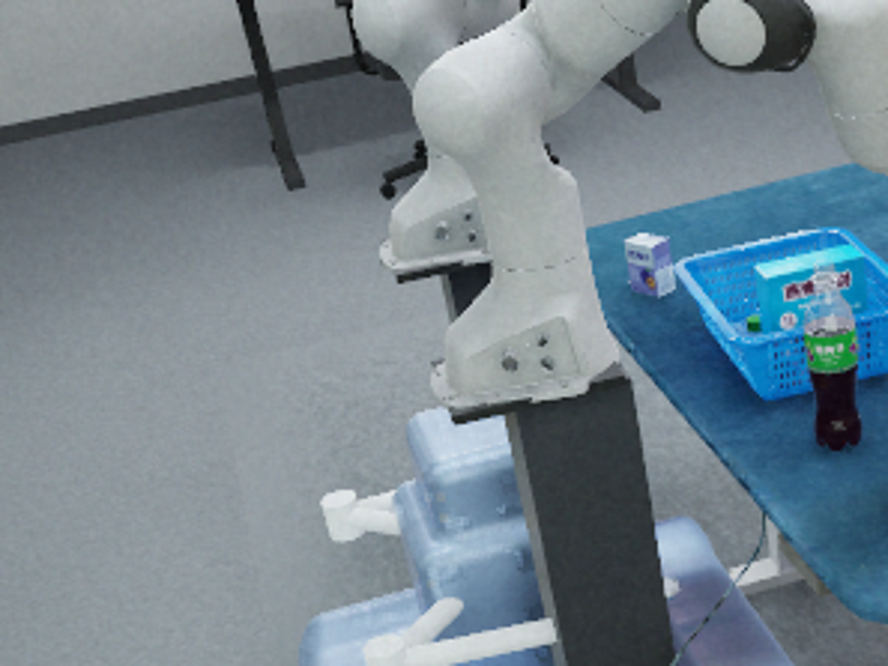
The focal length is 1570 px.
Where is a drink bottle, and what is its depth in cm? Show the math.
Location: (820, 330)
Opposite edges: (825, 260), (838, 450)
Apparent size = √((838 - 825)² + (450 - 260)²) = 190 px
Actual size ≈ 23.9 cm
Distance = focal length · actual size / apparent size = 1570 · 23.9 / 190 = 197.5 cm
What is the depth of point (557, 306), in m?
1.766
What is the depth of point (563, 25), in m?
1.558
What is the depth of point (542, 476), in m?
1.849
